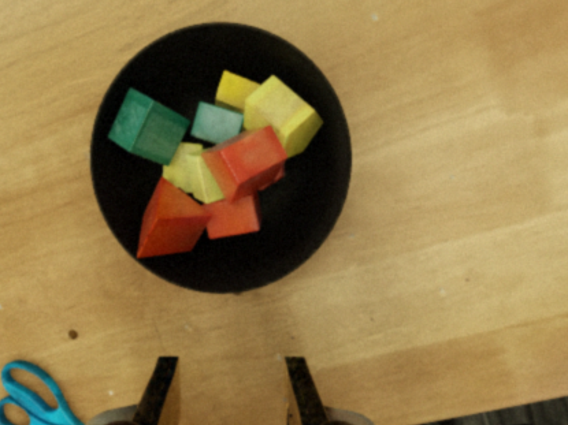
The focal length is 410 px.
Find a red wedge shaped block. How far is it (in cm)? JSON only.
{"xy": [175, 223], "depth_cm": 27.5}
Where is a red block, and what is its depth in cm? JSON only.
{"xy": [255, 146], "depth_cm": 25.8}
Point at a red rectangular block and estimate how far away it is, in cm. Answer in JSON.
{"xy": [248, 207], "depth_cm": 29.0}
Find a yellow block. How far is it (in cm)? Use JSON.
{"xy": [301, 119], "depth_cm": 25.9}
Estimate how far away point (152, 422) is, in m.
0.100
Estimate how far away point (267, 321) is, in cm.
34.9
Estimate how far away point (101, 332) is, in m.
0.374
